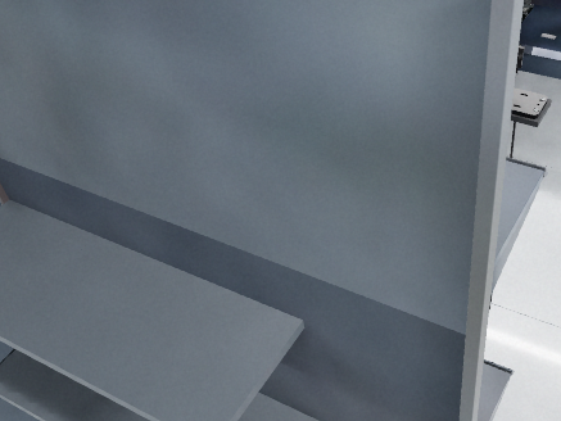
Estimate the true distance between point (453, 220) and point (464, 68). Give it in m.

about 0.25 m

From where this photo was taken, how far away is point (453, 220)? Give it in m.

about 1.00 m

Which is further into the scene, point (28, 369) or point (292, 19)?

point (28, 369)

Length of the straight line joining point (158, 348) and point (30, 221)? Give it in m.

about 0.54 m

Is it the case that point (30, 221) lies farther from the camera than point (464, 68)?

yep

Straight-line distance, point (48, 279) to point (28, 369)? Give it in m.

about 0.45 m

